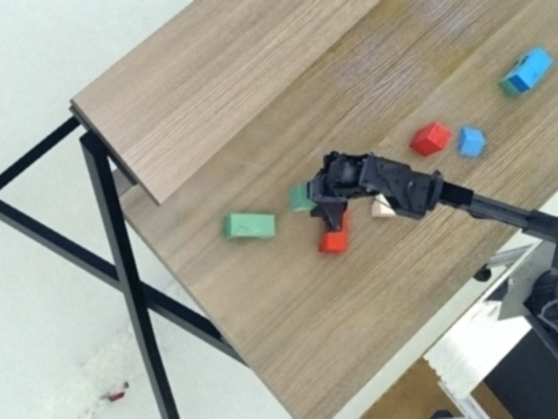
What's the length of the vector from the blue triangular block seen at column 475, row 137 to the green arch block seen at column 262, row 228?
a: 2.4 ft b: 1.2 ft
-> b
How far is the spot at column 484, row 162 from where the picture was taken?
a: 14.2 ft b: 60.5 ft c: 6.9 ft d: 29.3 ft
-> c
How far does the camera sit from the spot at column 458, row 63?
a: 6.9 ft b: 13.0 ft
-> a
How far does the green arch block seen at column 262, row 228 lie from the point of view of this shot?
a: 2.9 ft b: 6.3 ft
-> b
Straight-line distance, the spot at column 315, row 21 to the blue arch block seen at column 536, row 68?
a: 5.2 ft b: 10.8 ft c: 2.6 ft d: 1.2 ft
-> d
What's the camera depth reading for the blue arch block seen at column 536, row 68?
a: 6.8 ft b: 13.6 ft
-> a
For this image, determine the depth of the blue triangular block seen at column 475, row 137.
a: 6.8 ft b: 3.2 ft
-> a
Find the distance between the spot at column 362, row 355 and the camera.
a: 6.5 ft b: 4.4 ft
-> a
